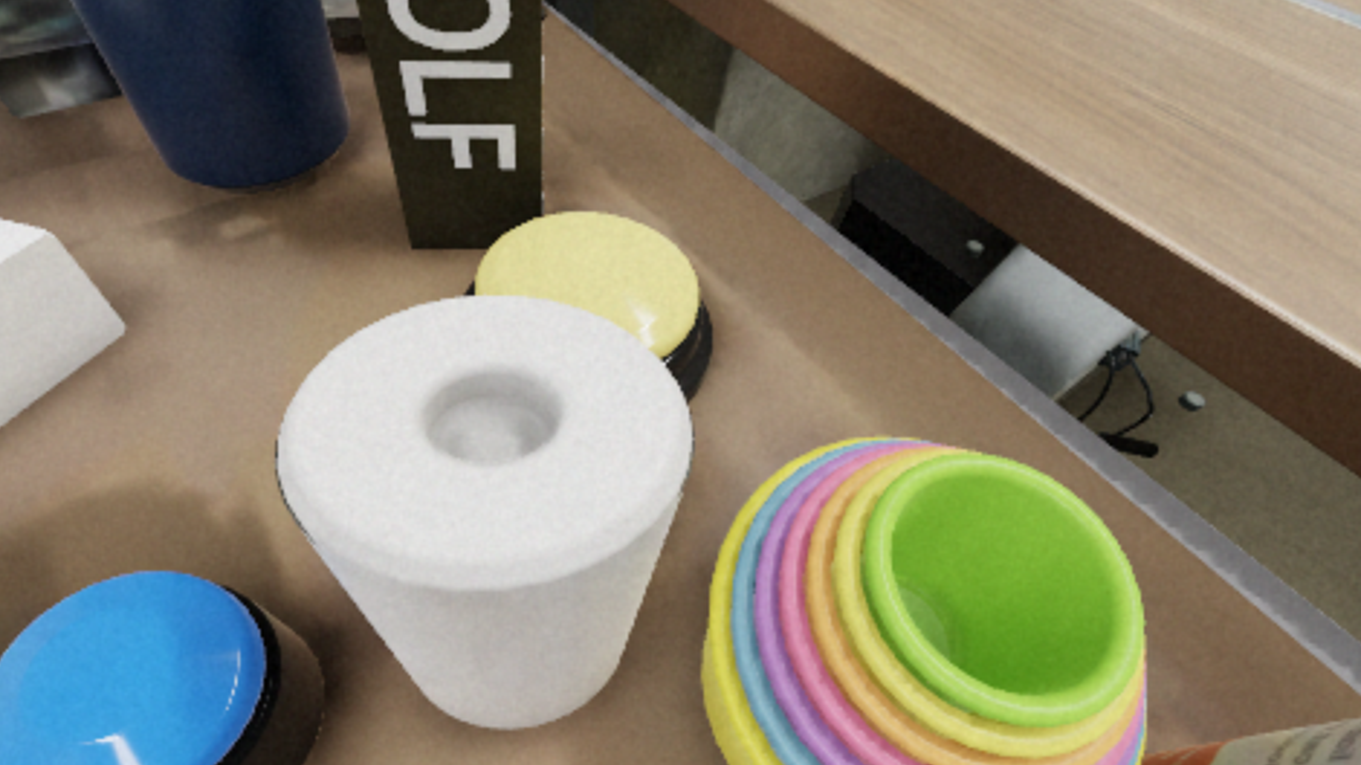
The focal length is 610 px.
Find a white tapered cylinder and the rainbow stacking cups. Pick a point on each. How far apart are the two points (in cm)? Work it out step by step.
White tapered cylinder: at (574, 476), depth ~ 7.6 cm
Rainbow stacking cups: at (716, 650), depth ~ 11.8 cm
Offset in the image plane ~ 4.3 cm
Depth offset = 11.8 - 7.6 = 4.2 cm
Total distance = sqrt(offset in the image plane**2 + depth offset**2) = sqrt(4.3**2 + 4.2**2) = 6.0 cm
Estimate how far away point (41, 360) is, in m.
0.186
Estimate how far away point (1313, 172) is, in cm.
21.7
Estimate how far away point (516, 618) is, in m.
0.079
